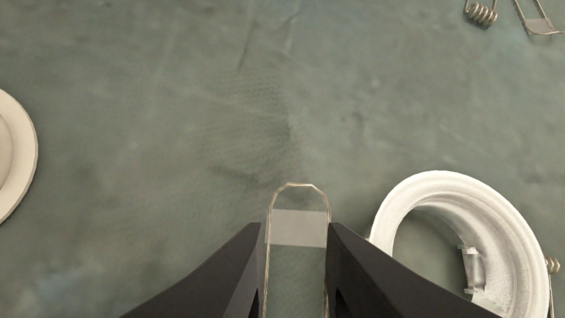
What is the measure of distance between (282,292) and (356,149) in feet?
0.205

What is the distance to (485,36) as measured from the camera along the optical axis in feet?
0.575

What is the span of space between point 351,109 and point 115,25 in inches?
3.97

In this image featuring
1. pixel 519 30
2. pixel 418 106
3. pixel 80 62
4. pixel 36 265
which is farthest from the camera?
pixel 519 30

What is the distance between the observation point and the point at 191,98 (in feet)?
0.437

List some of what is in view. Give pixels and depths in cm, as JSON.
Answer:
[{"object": "metal spring clip", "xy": [532, 28], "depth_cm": 18.0}, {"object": "white housing", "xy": [514, 287], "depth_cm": 11.0}]

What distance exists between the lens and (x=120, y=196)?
117 mm

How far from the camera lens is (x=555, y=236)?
0.146 meters

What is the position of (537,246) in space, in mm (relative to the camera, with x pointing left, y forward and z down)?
(-82, 110, 28)

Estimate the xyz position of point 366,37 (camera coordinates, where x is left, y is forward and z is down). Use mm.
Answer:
(-39, 160, -56)

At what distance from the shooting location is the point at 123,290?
0.108 meters

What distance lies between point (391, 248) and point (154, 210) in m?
0.078

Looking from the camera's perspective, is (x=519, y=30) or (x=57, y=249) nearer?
(x=57, y=249)

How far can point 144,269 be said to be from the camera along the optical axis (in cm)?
11.1

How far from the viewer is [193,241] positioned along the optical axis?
11.7 centimetres

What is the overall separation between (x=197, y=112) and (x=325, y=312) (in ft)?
0.279

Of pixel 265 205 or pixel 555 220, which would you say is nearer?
pixel 265 205

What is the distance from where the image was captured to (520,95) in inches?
6.59
